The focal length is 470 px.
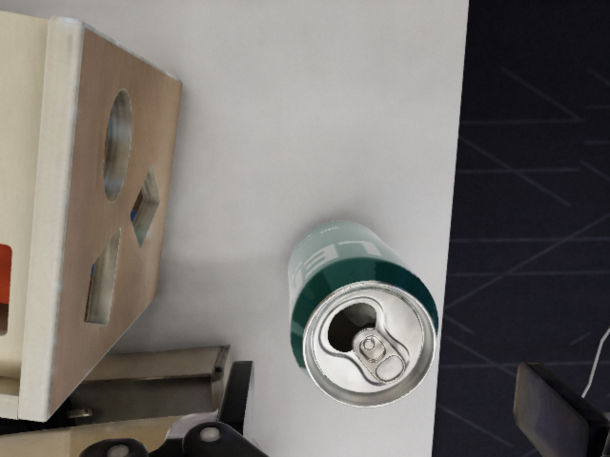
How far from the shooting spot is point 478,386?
3.761ft

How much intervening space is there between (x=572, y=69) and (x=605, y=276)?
487mm

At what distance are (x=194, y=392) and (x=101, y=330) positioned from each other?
10.5cm

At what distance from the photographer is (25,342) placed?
0.529ft

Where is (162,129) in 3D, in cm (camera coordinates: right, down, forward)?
(-7.7, -5.4, 25.5)

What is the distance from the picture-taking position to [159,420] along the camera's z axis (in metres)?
0.21

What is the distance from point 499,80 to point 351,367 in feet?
3.28

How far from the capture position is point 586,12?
100.4 centimetres

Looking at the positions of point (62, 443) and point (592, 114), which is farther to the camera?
point (592, 114)

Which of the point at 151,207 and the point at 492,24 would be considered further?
the point at 492,24

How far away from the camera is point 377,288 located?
7.45 inches

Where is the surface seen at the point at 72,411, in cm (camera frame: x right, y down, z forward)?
(-14.1, 11.2, 28.6)

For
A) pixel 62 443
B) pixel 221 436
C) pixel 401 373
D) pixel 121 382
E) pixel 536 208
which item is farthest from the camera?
pixel 536 208

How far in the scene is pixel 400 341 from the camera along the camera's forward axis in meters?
0.19

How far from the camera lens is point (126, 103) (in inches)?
7.83

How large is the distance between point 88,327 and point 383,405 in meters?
0.12

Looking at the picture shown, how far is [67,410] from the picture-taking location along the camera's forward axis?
286 millimetres

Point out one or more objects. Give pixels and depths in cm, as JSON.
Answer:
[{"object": "green soda can", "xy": [354, 307], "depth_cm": 20.0}]
